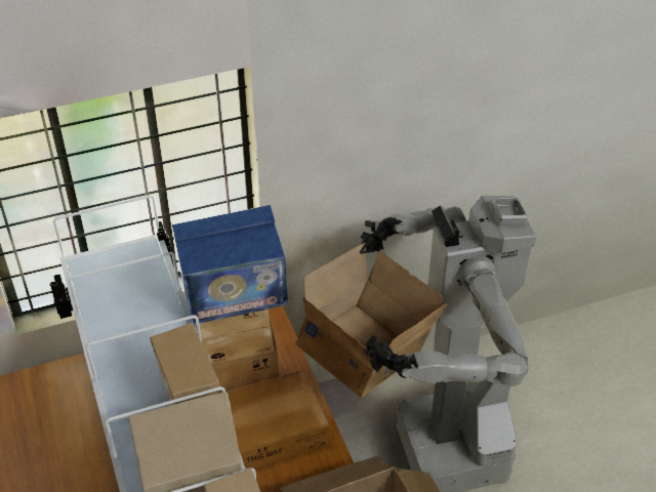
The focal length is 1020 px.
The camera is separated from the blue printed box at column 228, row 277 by 395cm.
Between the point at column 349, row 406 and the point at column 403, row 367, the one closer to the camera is the point at column 403, row 367.
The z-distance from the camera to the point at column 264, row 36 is 411cm.
